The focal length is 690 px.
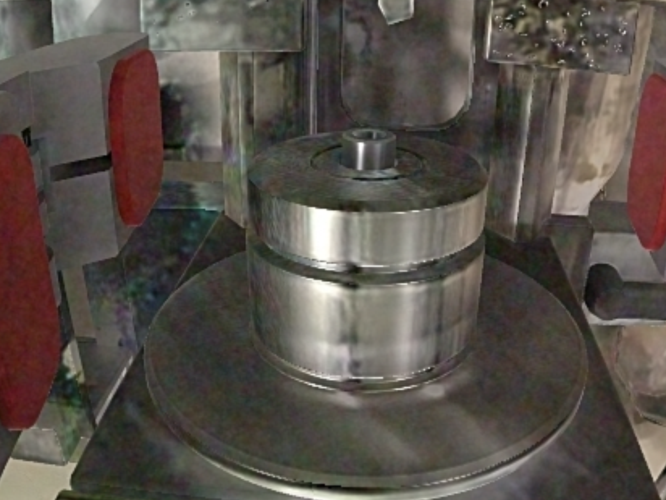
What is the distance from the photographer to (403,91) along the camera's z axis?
393 mm

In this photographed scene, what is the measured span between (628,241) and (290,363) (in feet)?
1.23

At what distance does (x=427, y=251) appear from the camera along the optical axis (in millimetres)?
173

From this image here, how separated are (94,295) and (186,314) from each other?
29.4 centimetres

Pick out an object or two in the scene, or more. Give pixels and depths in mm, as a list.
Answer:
- silver lathe chuck (390, 277): 175 mm
- small black switch handle (602, 298): 467 mm

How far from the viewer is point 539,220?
0.29 metres

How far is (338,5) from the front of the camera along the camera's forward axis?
0.941 feet

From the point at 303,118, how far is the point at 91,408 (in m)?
0.25

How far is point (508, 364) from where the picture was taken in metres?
0.20

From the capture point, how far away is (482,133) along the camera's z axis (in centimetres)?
30.4

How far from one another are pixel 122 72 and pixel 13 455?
0.37m

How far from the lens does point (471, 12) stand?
36.1 cm

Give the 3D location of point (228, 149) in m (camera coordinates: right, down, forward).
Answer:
(-0.046, -0.044, 0.299)

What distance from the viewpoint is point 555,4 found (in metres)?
0.24

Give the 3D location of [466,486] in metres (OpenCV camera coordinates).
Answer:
(0.032, 0.058, 0.160)
